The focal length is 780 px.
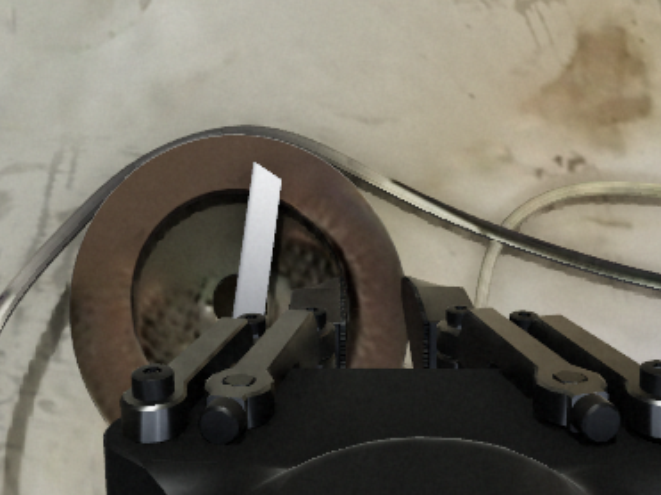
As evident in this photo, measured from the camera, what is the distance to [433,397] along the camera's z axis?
0.134 m

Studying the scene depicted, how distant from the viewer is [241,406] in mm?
119

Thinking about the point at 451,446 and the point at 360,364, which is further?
the point at 360,364

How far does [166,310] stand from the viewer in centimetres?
23.6

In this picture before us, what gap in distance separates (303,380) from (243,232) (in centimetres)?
10.9

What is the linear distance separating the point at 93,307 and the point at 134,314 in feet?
0.039

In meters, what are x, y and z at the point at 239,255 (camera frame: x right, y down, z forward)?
(-0.028, 0.002, 0.242)

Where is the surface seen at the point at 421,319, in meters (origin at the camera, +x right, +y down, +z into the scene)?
(0.021, 0.016, 0.180)

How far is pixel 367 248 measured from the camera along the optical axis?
0.237 meters

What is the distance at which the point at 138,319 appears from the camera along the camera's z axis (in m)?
0.232

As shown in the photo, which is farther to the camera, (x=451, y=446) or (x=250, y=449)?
(x=250, y=449)

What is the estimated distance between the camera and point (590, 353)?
0.135 metres

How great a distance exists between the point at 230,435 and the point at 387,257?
0.418ft

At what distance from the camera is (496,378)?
142mm

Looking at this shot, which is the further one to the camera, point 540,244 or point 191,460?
point 540,244

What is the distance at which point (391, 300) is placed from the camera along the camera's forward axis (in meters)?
0.235

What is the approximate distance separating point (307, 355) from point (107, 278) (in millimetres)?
96
